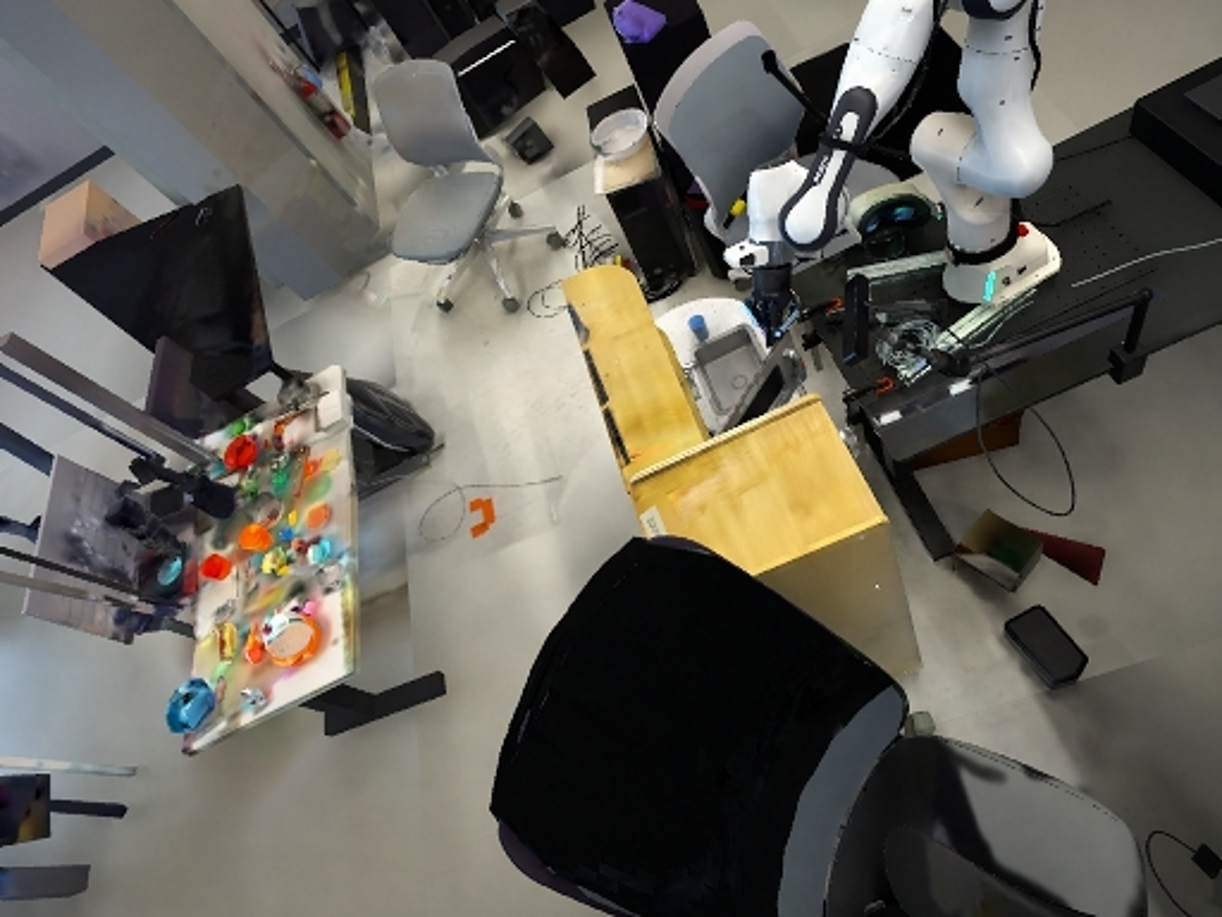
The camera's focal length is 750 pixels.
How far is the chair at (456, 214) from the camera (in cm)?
297.4
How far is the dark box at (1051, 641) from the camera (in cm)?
181.5
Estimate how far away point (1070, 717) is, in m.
1.829
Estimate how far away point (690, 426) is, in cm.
146.7
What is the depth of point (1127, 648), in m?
1.848
